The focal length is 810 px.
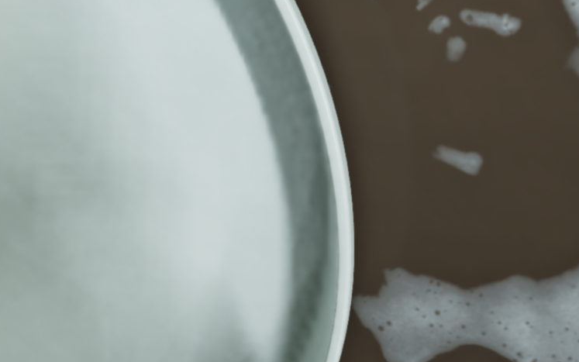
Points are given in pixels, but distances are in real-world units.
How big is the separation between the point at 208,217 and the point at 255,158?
1.7cm

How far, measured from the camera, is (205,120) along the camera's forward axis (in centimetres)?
15.8

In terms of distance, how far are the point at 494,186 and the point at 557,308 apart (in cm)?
2.5

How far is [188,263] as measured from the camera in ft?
0.560

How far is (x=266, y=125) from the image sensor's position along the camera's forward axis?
154mm

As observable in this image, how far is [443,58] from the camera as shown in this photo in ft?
0.466

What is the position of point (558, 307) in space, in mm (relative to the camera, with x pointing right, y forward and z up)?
(48, 148, -23)

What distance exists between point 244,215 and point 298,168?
0.016m

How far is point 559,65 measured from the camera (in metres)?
0.136

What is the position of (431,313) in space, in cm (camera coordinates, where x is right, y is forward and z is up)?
(2.7, 15.8, -2.5)

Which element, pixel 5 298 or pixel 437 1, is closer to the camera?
pixel 437 1

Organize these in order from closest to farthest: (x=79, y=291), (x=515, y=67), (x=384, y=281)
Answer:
(x=515, y=67)
(x=384, y=281)
(x=79, y=291)

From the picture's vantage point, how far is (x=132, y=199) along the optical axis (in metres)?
0.170

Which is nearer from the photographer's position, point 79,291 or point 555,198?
point 555,198

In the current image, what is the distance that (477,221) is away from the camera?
150mm

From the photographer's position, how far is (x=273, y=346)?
170mm

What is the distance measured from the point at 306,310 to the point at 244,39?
5.5 centimetres

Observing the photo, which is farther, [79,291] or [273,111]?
[79,291]

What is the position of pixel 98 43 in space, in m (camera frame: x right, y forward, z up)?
(-0.038, 0.161, 0.027)

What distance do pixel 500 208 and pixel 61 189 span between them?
92 mm

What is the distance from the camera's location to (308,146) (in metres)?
0.152

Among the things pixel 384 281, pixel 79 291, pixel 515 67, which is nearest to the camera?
pixel 515 67

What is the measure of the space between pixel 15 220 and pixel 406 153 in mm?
91
